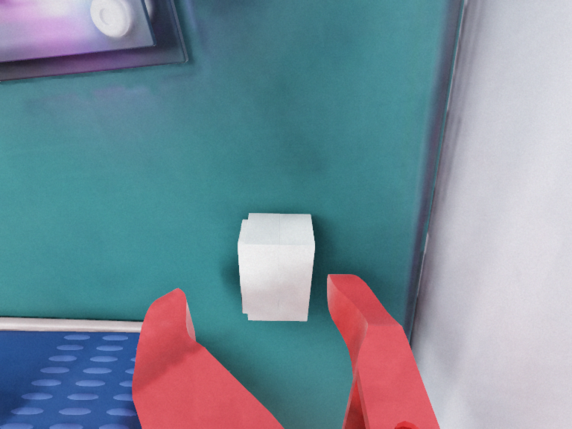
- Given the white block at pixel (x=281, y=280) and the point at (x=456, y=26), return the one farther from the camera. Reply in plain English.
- The white block at pixel (x=281, y=280), by depth.
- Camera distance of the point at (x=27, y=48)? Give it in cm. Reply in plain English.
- 6.1 centimeters or so.
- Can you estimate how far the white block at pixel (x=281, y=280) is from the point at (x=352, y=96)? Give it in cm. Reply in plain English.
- The distance is about 5.4 centimeters.
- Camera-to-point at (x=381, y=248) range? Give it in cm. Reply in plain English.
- 10.4 centimeters, roughly.
